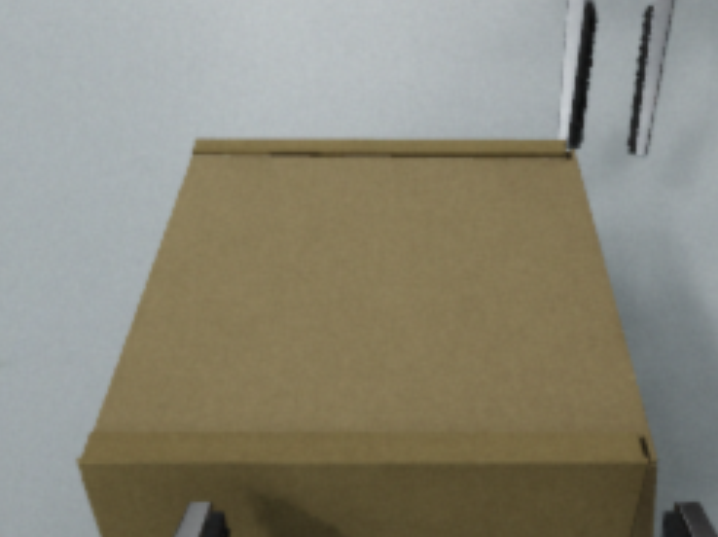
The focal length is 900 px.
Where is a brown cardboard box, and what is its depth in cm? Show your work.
Position in the image: (363, 421)
Edges: (99, 414), (645, 414)
Apparent size = 645 - 99 = 546 px
True size ≈ 10.1 cm
Depth = focal length × true size / apparent size = 900 × 10.1 / 546 = 16.6 cm
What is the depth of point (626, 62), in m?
0.450
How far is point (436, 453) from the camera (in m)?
0.157
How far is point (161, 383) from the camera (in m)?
0.171
